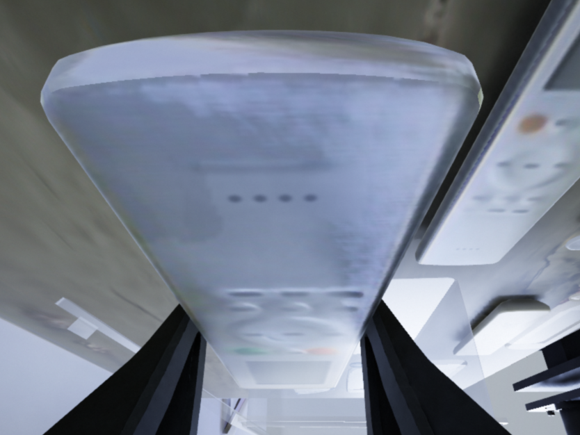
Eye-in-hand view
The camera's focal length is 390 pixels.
Tell me the distance between the large white remote @ (265, 122) and the small white remote @ (510, 325). I need it in cm. Round it. -> 39cm.
Can you tell how far the spot at pixel (133, 212) is from the camera? I need it in cm. Round it. -> 6cm.
From this vantage point, how far off is the large white remote @ (265, 122)? I need it in cm. Round it. -> 5cm.
What's the distance from my viewpoint to the small white remote @ (510, 325)? I need it in cm. Round it. -> 36cm.
From where the camera stands, is the spot at pixel (32, 13) or the spot at pixel (427, 99) closer? -> The spot at pixel (427, 99).
What depth would a depth sensor at the camera report for the spot at pixel (345, 283)? I need it in cm. Round it. -> 9cm.
In this picture, how far from the camera is the spot at pixel (42, 168)? I need it in cm. Round it. -> 20cm.
Which of the two, the spot at pixel (227, 275) or the spot at pixel (573, 69), is further from the camera? -> The spot at pixel (573, 69).
